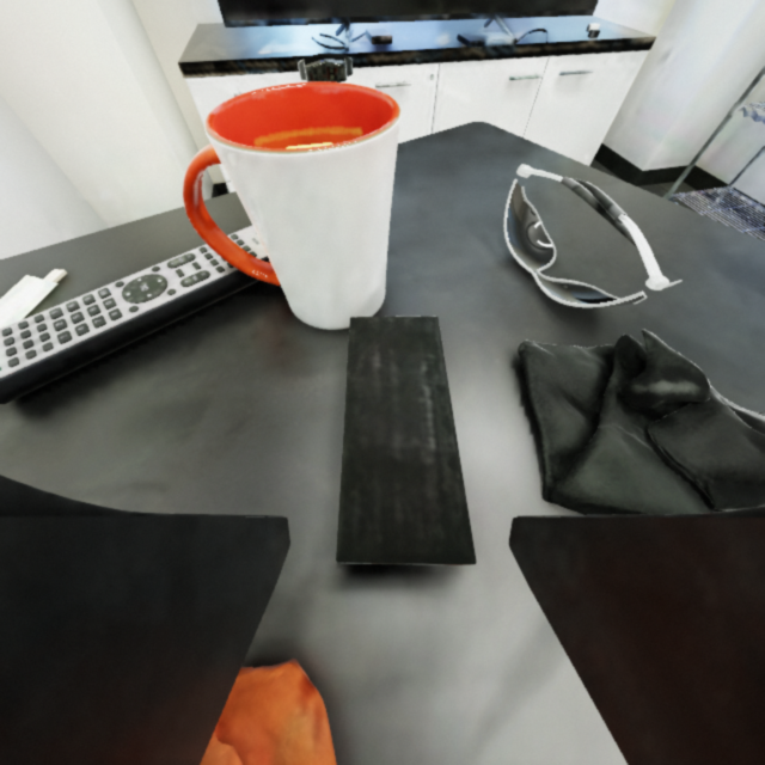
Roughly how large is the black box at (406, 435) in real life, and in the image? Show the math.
Real size ≈ 12.5 cm
Edge pixels: (406, 315), (406, 563)
Size in the image = 563 - 315 = 248 px
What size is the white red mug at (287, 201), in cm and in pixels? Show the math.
Real size ≈ 11.6 cm
Edge pixels: (183, 192), (390, 211)
Size in the image = sqrt((390 - 183)^2 + (211 - 192)^2) = 208 px
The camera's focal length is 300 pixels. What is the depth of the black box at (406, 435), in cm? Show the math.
Depth = focal length * real size / size in the image = 300 * 12.5 / 248 = 15.1 cm
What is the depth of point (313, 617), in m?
0.125
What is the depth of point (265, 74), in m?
1.050
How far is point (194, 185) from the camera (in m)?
0.162
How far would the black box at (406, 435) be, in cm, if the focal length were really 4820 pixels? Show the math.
Depth = focal length * real size / size in the image = 4820 * 12.5 / 248 = 242.9 cm
